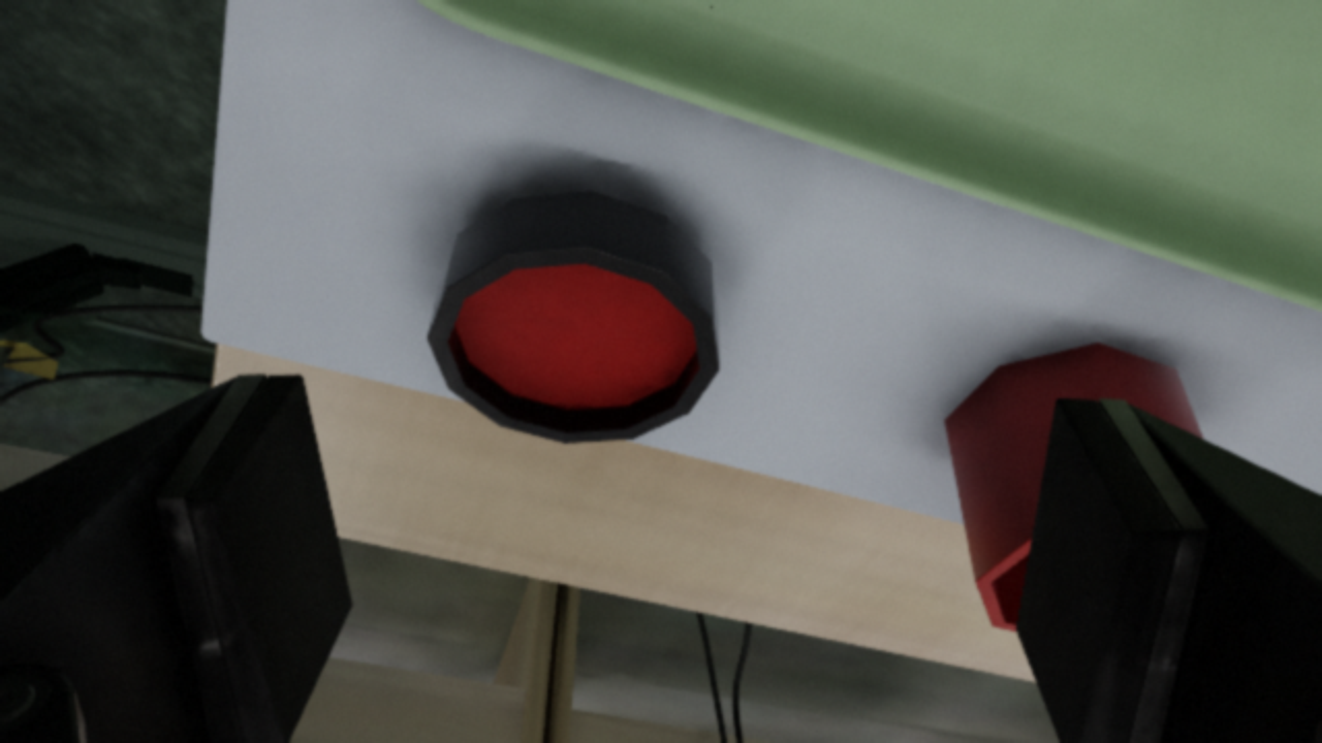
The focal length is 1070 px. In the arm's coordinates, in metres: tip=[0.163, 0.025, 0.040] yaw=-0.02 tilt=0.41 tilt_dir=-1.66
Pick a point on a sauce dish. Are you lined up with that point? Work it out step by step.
Sauce dish: at (550, 310)
Where the gripper would land: (687, 71)
Gap right in the picture ≈ -0.023 m
Gap up in the picture ≈ -0.048 m
Picture right, in the arm's axes = (cos(yaw), sin(yaw)) = (cos(-0.02), sin(-0.02)) = (1.000, -0.020)
Picture up, in the arm's axes = (-sin(yaw), cos(yaw)) = (0.020, 1.000)
Move = gap right × picture right + gap up × picture up = -0.023 × (1.000, -0.020) + (-0.048) × (0.020, 1.000) = (-0.024, -0.048) m
Goal = tip + move = (0.163, 0.025) + (-0.024, -0.048) = (0.139, -0.023) m
Distance to move = √((-0.024)² + (-0.048)²) = 0.054 m
Lined up (within 0.02 m)? 0.054 ≥ 0.02, so no
